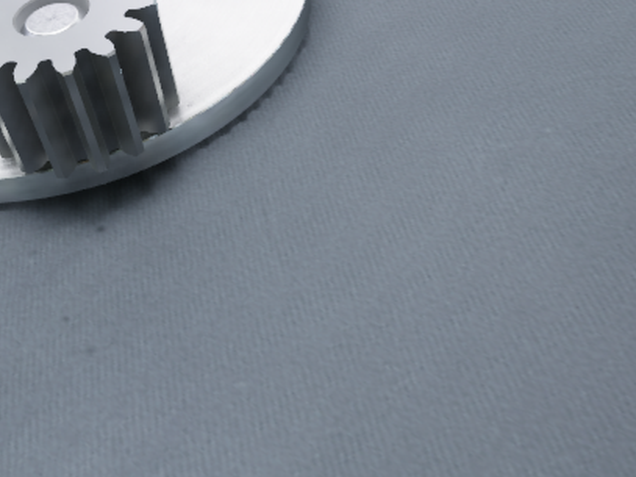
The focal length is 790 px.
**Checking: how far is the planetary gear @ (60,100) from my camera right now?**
0.15 meters

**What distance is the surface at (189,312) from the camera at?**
0.14 meters

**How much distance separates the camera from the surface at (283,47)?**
0.19 meters

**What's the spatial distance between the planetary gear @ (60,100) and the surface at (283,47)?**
0.06 meters

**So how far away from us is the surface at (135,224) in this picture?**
0.16 meters

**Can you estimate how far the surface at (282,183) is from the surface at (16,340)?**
0.06 meters

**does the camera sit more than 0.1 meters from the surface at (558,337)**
yes

